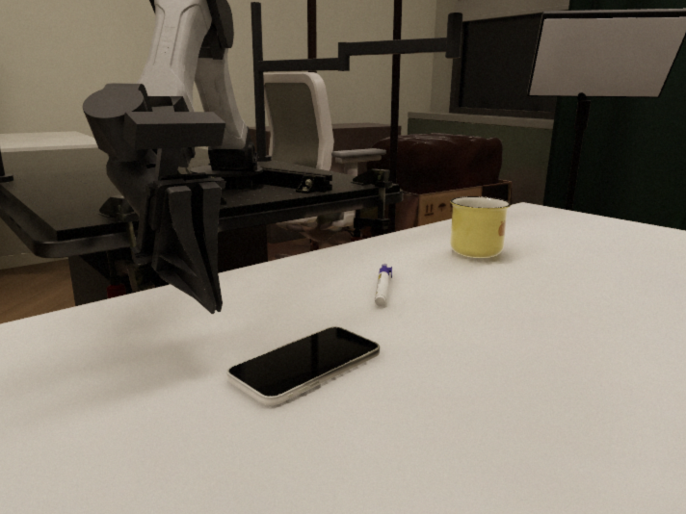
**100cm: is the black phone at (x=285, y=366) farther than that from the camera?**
nope

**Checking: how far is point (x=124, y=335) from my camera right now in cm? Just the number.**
59.3

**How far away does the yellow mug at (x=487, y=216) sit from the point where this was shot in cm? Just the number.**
84.1

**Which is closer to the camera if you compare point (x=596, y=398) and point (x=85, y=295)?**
point (x=596, y=398)

